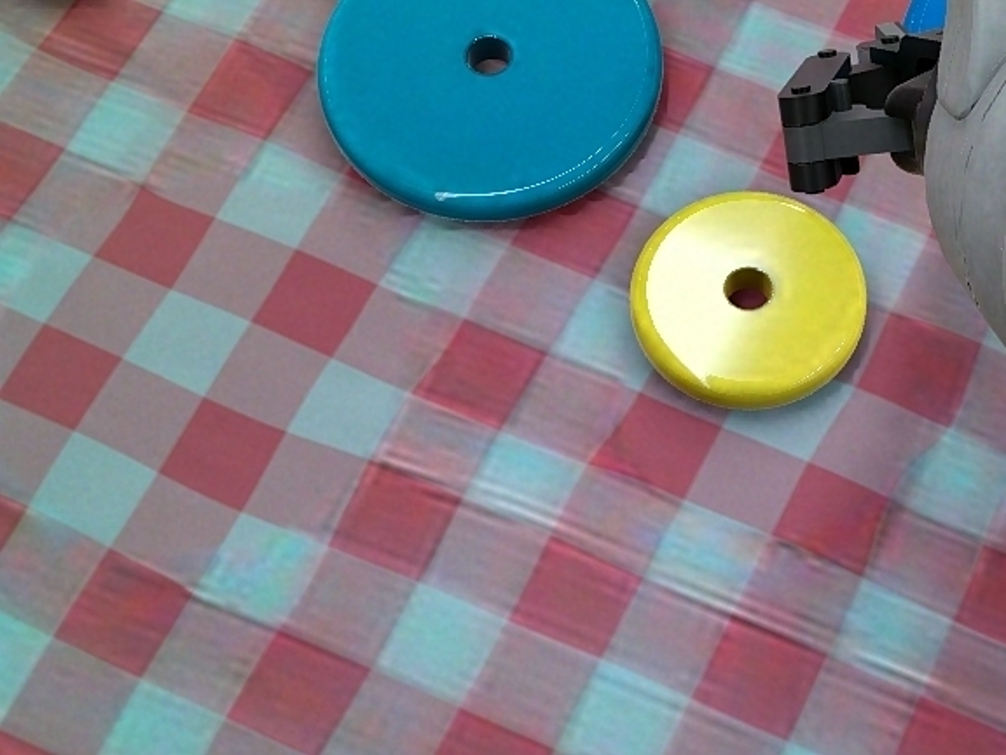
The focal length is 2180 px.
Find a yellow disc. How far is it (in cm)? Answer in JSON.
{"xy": [760, 257], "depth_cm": 70.2}
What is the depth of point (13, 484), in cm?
68.9
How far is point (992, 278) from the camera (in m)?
0.41
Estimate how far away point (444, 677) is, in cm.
66.0
